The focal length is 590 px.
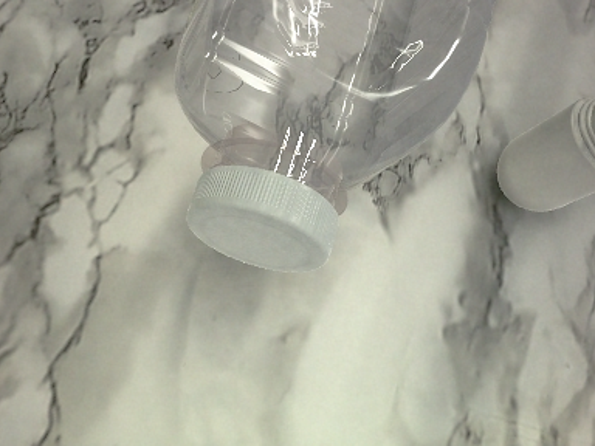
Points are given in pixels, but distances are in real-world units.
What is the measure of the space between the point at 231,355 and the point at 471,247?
4.35 inches

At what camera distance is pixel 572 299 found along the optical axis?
0.834 feet

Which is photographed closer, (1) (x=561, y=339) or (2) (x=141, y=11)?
(2) (x=141, y=11)

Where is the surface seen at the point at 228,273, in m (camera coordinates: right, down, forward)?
(-0.022, 0.016, 0.190)

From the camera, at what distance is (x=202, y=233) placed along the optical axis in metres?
0.16

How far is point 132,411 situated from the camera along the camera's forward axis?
16.5cm

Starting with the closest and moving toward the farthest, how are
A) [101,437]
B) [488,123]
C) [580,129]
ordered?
[101,437] < [580,129] < [488,123]

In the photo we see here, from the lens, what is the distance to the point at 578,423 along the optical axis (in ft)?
0.77

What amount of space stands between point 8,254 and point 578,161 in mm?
189

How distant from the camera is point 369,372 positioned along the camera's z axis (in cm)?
20.2

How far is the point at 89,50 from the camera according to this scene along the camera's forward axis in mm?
193

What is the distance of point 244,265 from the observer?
0.19m

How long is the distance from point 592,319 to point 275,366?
14.9cm

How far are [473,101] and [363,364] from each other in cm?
13.3

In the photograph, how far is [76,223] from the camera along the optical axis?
175 millimetres

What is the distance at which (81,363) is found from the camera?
163 millimetres

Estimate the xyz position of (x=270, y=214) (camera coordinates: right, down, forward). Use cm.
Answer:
(-0.6, -0.2, 14.1)

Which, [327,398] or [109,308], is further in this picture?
[327,398]

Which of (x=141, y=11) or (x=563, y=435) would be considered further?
(x=563, y=435)

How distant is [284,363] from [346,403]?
0.083ft

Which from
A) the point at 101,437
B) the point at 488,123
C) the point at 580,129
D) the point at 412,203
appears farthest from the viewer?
the point at 488,123

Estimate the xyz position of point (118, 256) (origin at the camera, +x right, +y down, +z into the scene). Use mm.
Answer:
(-54, 10, 177)

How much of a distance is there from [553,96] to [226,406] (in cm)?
21.9
